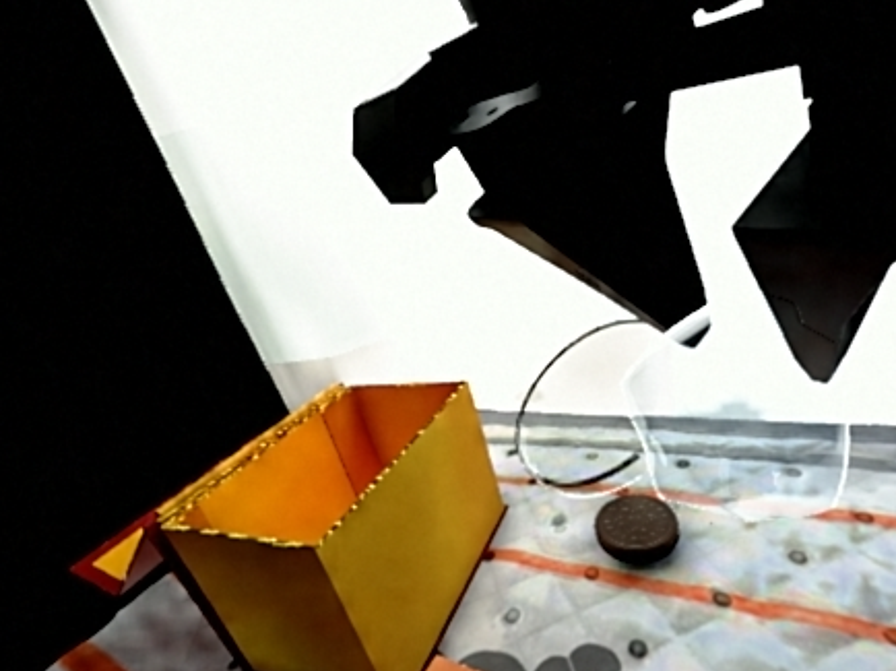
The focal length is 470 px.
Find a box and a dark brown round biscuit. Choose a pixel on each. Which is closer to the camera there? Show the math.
Box: pixel (391, 558), depth ~ 20.8 cm
Dark brown round biscuit: pixel (628, 527), depth ~ 26.6 cm
Comparison: 20.8 < 26.6
Closer: box
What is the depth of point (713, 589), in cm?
23.1
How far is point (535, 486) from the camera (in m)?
0.34
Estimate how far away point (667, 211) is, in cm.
12.6
